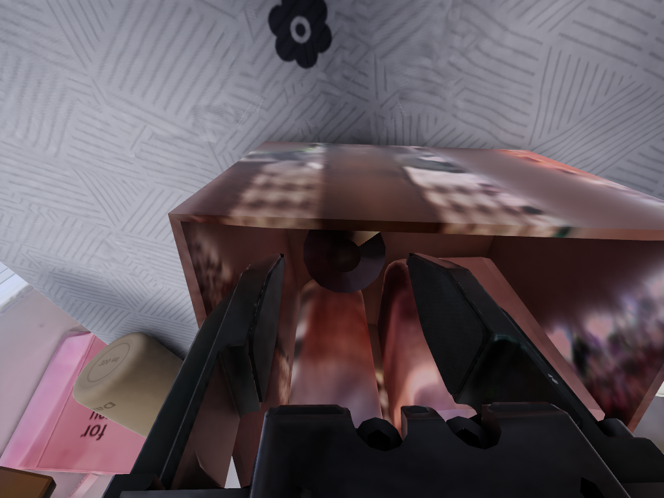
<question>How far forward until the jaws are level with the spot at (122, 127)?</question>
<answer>~9.1 centimeters</answer>
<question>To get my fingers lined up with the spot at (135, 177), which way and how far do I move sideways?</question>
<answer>Left 14.2 centimeters</answer>
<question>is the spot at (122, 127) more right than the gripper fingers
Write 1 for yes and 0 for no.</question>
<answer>0</answer>
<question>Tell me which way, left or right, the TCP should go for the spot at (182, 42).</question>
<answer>Left</answer>
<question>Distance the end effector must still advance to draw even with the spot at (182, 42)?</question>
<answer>~8.5 centimeters</answer>
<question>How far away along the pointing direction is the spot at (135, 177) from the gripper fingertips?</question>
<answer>~9.4 centimeters</answer>
